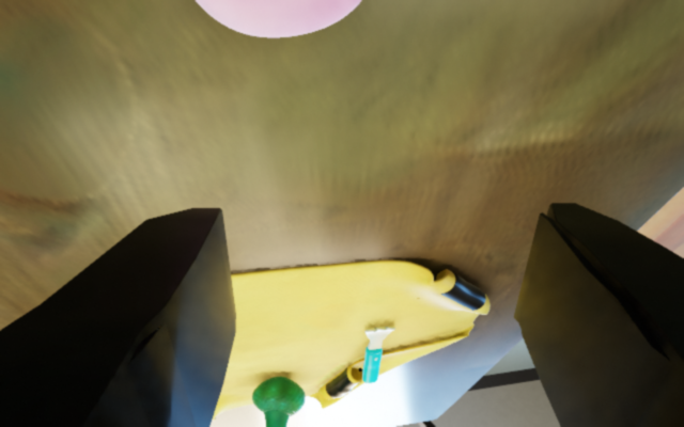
The estimated depth of the fork at x=373, y=354 from the camera is 35.9 cm.
The surface at x=27, y=120 and the fork at x=373, y=354 sit about 29.1 cm from each other.
Judging by eye, the surface at x=90, y=0 is 11.4 cm from the camera.
The surface at x=436, y=394 lies at roughly 59.2 cm from the camera.
From the viewpoint of this photo, the surface at x=145, y=195 is 17.9 cm away.
The camera sees the surface at x=352, y=264 at a depth of 24.9 cm.
